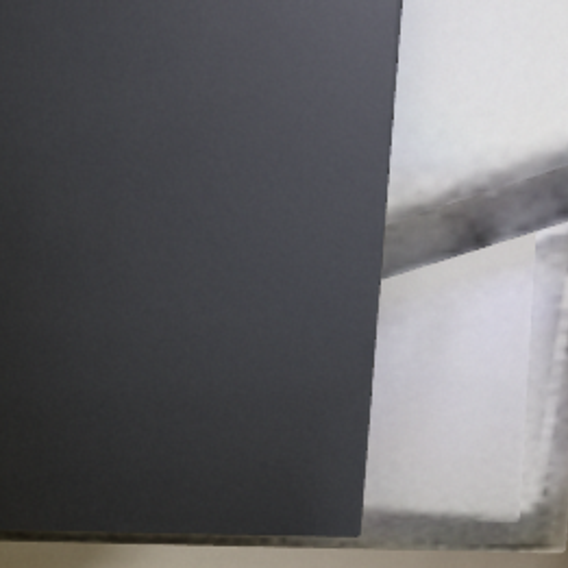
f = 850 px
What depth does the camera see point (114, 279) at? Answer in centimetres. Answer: 9.8 centimeters
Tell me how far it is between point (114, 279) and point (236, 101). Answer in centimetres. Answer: 2.6 centimeters
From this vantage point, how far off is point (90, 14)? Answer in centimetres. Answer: 8.1 centimeters
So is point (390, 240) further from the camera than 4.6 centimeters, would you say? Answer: yes
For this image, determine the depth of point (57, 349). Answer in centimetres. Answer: 10.3 centimeters
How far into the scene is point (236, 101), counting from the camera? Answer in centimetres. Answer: 8.6 centimeters
